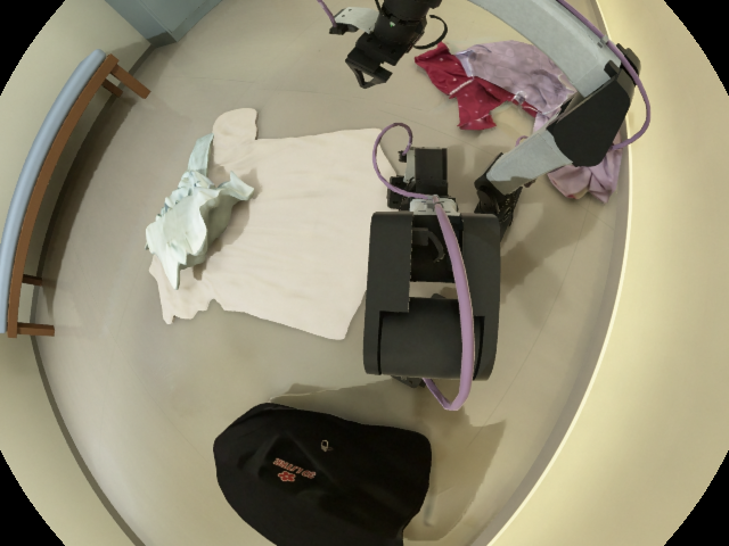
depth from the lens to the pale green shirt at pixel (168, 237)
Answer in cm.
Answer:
66.0cm
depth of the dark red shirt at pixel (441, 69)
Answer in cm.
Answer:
66.2cm
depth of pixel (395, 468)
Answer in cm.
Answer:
44.1cm
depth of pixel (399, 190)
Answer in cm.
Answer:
38.4cm
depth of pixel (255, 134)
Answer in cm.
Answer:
76.9cm
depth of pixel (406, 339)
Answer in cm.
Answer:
17.9cm
